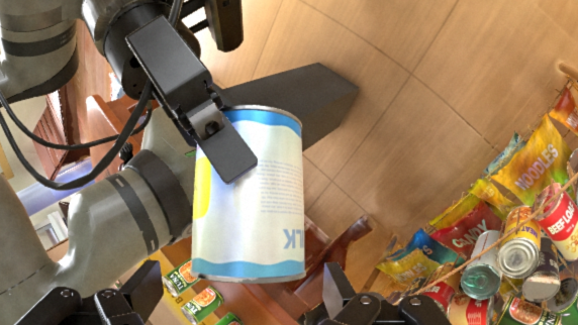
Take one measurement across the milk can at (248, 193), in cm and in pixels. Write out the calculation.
True size ≈ 10.1 cm
Endpoints: (248, 105), (248, 283)
Size in pixels = 283 − 105 = 178 px
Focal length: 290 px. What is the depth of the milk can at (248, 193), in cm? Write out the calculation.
Distance = focal length × true size ÷ size in pixels = 290 × 10.1 ÷ 178 = 16.5 cm
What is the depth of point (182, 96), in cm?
14.4
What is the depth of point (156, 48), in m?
0.148
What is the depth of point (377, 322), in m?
0.086
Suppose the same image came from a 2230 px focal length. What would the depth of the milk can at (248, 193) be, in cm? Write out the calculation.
Distance = focal length × true size ÷ size in pixels = 2230 × 10.1 ÷ 178 = 126.5 cm
